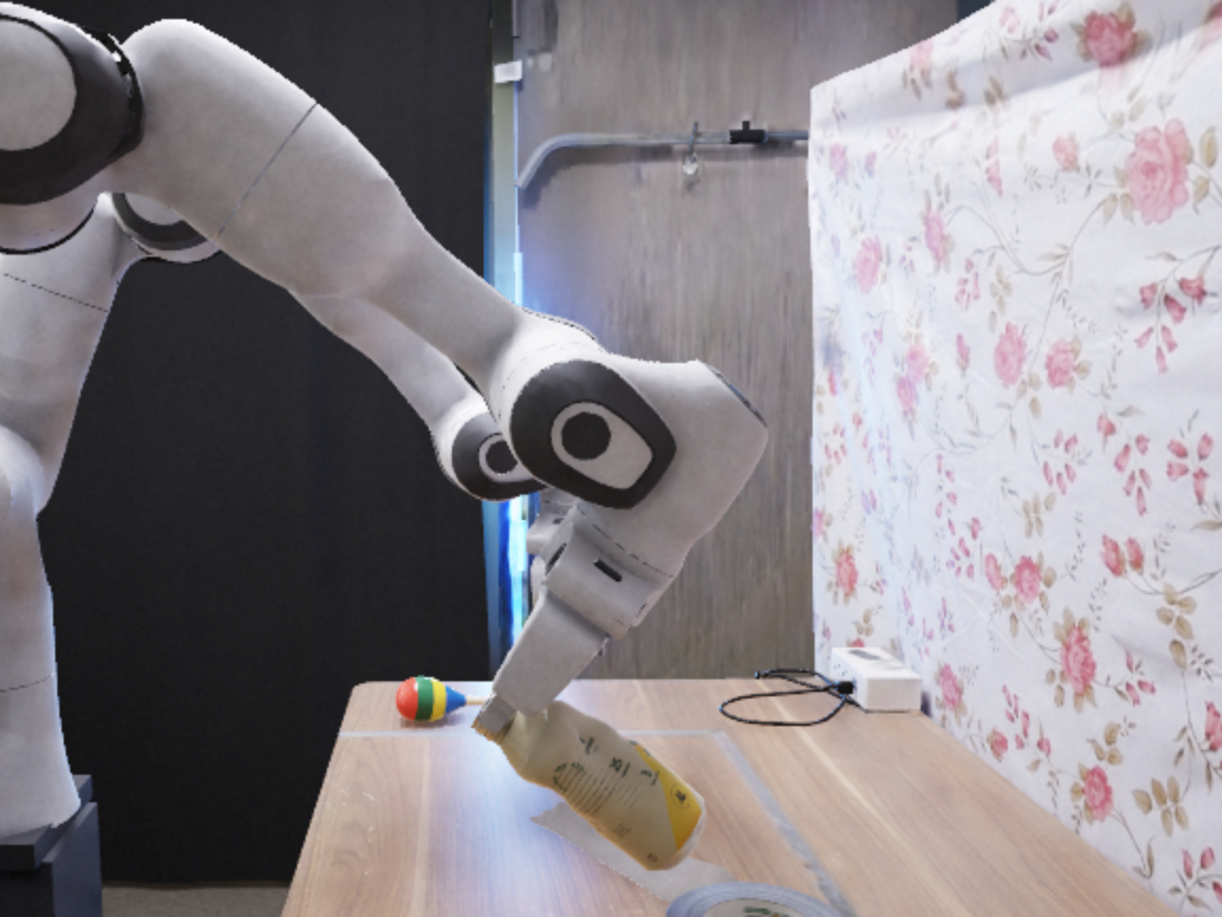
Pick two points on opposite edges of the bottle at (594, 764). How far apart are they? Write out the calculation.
True size ≈ 6.6 cm
Opposite edges: (566, 804), (619, 732)
Apparent size = √((619 - 566)² + (804 - 732)²) = 89 px
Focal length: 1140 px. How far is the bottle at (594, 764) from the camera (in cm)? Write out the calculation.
Distance from the camera = focal length × true size / apparent size = 1140 × 6.6 / 89 = 84.5 cm
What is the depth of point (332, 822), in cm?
113.8
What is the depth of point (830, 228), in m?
1.680
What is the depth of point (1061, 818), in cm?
111.8
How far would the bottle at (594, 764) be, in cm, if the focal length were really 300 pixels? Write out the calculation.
Distance from the camera = focal length × true size / apparent size = 300 × 6.6 / 89 = 22.2 cm
